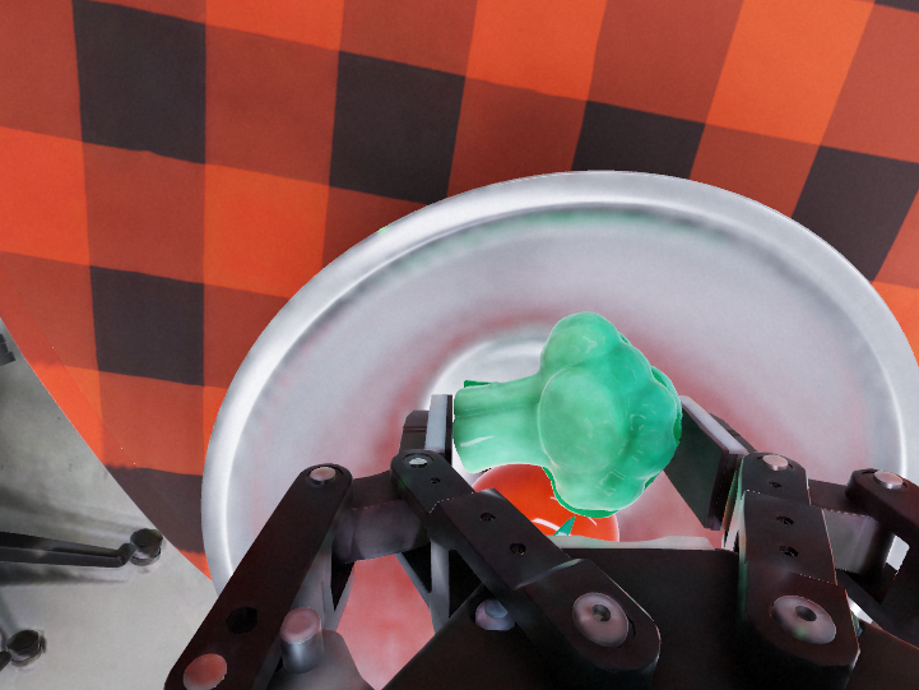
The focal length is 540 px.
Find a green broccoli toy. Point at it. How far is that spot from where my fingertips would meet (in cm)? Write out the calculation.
Where the fingertips would meet: pixel (553, 417), depth ≈ 17.1 cm
Green broccoli toy: pixel (594, 455), depth ≈ 12.9 cm
Ahead = object depth − fingertip depth = 12.9 − 17.1 = -4.2 cm
Right of the fingertips ≈ 0.2 cm
Down from the fingertips ≈ 0.7 cm
Total distance = √(ahead² + right² + down²) = √((-4.2)² + 0.2² + 0.7²) = 4.3 cm
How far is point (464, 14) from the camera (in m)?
0.17
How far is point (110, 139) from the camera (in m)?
0.18
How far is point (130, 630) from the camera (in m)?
1.23
